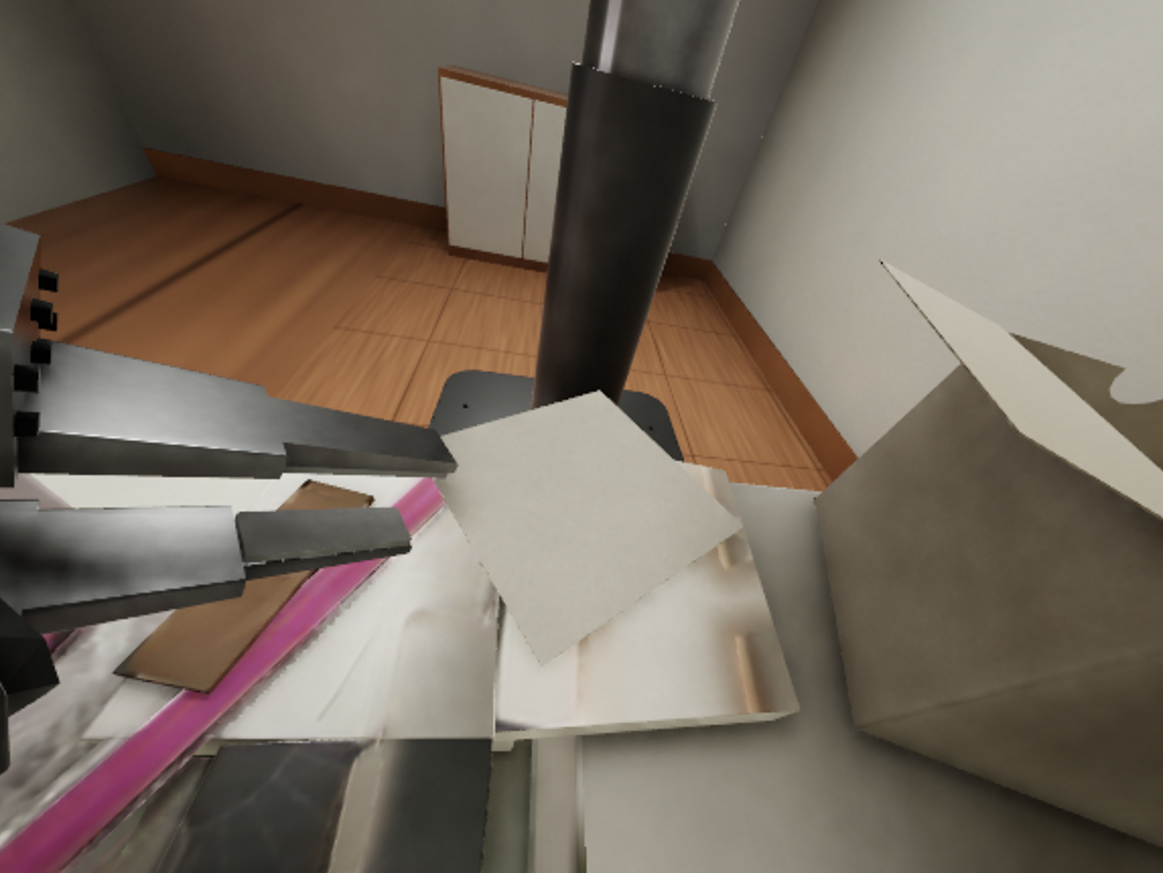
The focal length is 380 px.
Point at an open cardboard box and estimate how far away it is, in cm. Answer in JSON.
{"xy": [1050, 616], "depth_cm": 8.9}
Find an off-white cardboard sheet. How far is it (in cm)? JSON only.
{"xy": [609, 508], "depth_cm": 15.3}
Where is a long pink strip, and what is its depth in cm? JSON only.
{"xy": [37, 865], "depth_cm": 14.7}
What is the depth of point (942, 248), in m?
1.277
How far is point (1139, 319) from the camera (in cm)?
84.9
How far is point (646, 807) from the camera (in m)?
0.107
